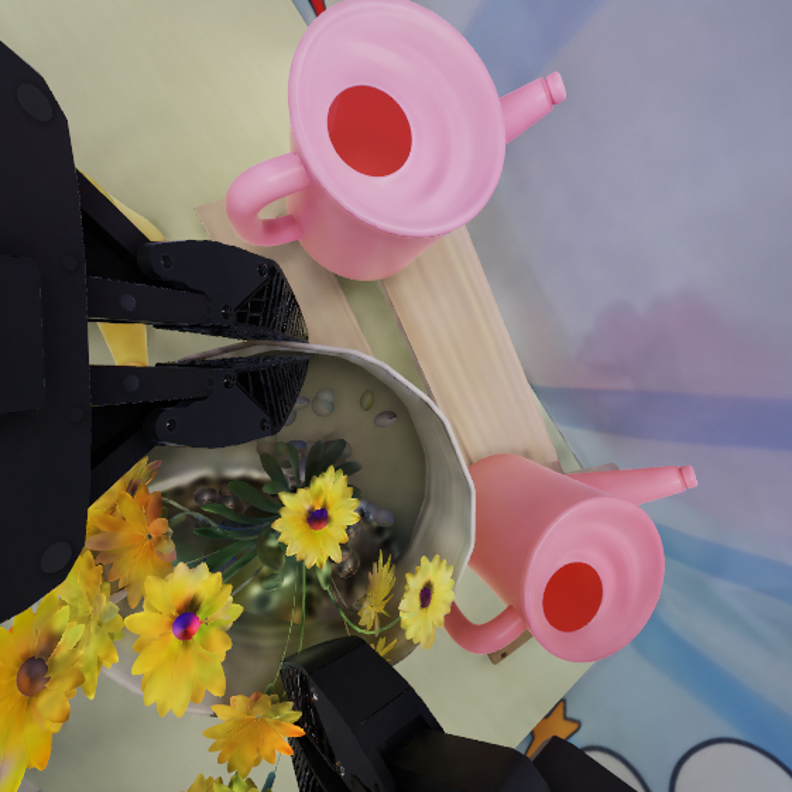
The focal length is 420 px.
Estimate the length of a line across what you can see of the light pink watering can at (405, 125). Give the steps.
True span ≈ 13.9 cm
Edge pixels: (334, 272), (453, 27)
Span in the image = √((453 − 334)² + (272 − 27)²) = 272 px
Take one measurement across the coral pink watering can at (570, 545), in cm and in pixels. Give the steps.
True span ≈ 11.7 cm
Edge pixels: (561, 659), (576, 473)
Span in the image = √((576 − 561)² + (659 − 473)²) = 187 px
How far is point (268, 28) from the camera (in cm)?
38.3
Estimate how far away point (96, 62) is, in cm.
34.4
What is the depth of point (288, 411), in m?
0.166
